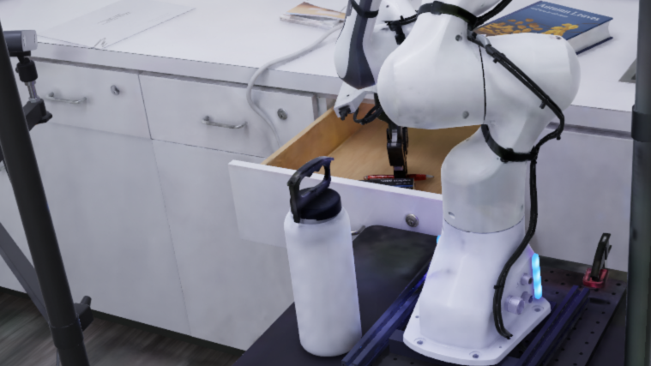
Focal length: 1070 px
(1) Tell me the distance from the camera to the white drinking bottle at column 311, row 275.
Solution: 1.43 meters, roughly.
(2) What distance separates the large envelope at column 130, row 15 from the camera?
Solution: It's 2.58 meters away.
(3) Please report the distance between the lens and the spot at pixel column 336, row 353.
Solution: 1.48 meters from the camera.
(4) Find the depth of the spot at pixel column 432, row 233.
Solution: It's roughly 1.76 meters from the lens.
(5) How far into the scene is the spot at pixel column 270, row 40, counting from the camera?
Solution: Estimated at 2.33 meters.
